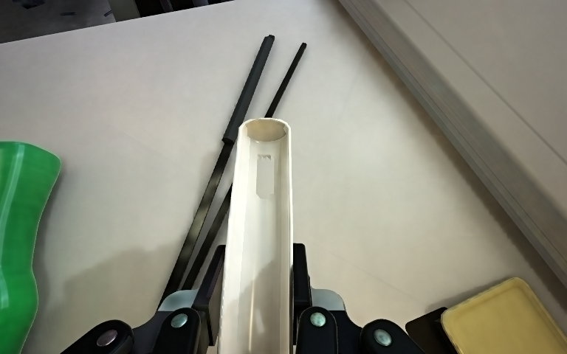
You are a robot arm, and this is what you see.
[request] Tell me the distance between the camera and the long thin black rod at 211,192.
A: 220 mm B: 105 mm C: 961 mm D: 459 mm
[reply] A: 220 mm
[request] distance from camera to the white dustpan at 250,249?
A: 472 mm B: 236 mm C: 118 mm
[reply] C: 118 mm
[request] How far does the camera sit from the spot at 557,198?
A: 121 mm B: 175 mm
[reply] B: 175 mm
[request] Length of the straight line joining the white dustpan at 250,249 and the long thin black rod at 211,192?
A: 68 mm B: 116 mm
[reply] B: 116 mm
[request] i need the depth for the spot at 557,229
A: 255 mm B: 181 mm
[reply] B: 181 mm
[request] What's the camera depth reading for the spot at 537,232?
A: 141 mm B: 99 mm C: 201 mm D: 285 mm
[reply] C: 201 mm
